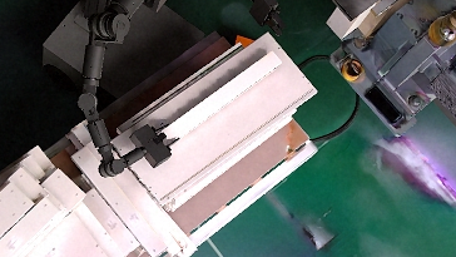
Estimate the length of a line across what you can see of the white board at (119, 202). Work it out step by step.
Actual span ≈ 53.6 cm
Endpoints: (77, 150), (160, 254)
Span in pixels = sqrt((160 - 77)^2 + (254 - 150)^2) = 133 px
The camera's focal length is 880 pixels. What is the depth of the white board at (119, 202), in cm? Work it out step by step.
Depth = focal length * actual span / span in pixels = 880 * 53.6 / 133 = 354.6 cm
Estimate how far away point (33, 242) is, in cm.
323.5
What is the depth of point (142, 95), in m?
3.795
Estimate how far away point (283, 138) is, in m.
3.843
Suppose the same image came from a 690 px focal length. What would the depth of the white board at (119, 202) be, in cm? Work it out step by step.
Depth = focal length * actual span / span in pixels = 690 * 53.6 / 133 = 278.1 cm
